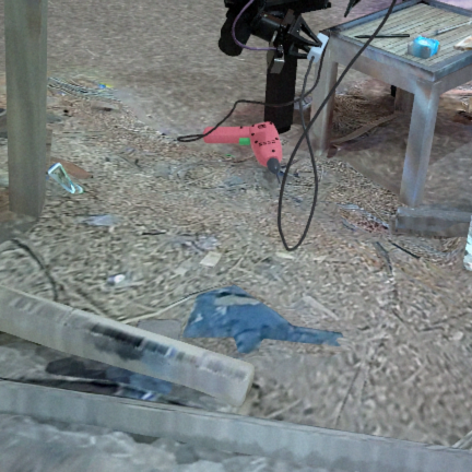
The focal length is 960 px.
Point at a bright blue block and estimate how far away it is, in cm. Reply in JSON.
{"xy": [425, 51], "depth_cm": 218.3}
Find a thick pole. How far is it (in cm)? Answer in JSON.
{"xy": [187, 370], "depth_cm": 166.5}
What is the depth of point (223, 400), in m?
1.661
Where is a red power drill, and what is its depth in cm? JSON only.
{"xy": [262, 148], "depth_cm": 240.6}
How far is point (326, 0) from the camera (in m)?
2.187
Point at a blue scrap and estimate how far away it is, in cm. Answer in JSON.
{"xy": [221, 304], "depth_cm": 192.7}
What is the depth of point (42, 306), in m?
1.755
